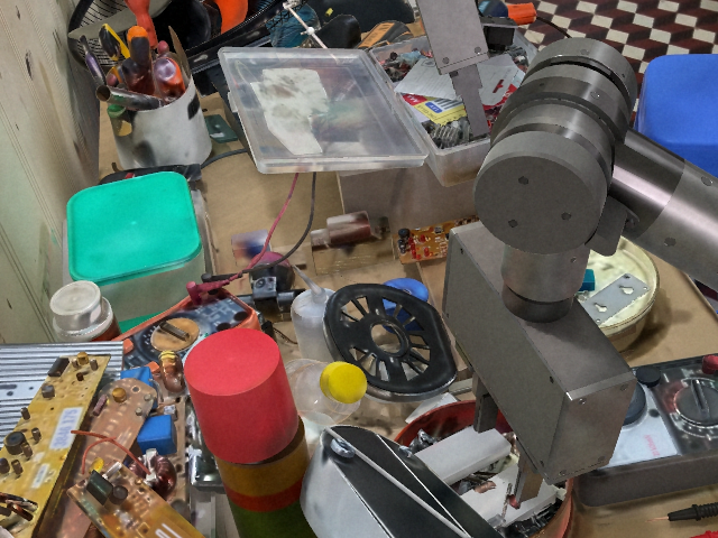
(1) how far away is the yellow circuit board at (x=26, y=454) from the camera in this shot
Solution: 61.7 cm
(2) What is the depth value of the surface at (x=488, y=6)?
Solution: 123.0 cm
(3) Find the distance between the clear plastic box at (x=362, y=119) and the camera.
Solution: 98.8 cm
(4) I'd like to know which is nearer the camera: the electrical component at (x=334, y=244) or the black fan motor cover at (x=427, y=387).
Solution: The black fan motor cover
(5) what depth is the surface at (x=507, y=358) at
Solution: 58.3 cm
(6) The yellow circuit board at (x=26, y=454) and the clear plastic box at (x=362, y=119): distance?
Solution: 51.0 cm
